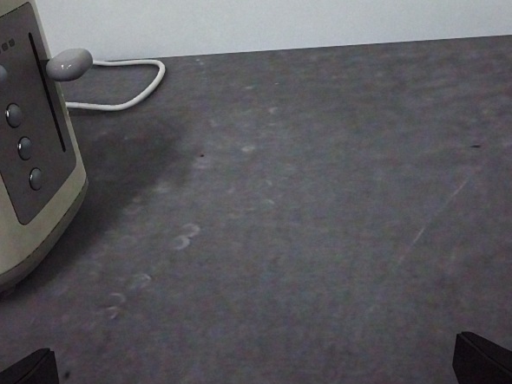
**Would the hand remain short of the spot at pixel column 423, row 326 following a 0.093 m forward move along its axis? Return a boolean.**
True

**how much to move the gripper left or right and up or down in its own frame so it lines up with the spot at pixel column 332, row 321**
Right by 0.048 m and down by 0.079 m.

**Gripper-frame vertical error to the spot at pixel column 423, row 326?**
Down by 0.076 m.

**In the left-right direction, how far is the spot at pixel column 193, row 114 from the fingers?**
Left by 0.043 m.

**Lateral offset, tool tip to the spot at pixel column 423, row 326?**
Right by 0.093 m.

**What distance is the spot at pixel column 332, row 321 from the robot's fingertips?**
About 0.175 m.

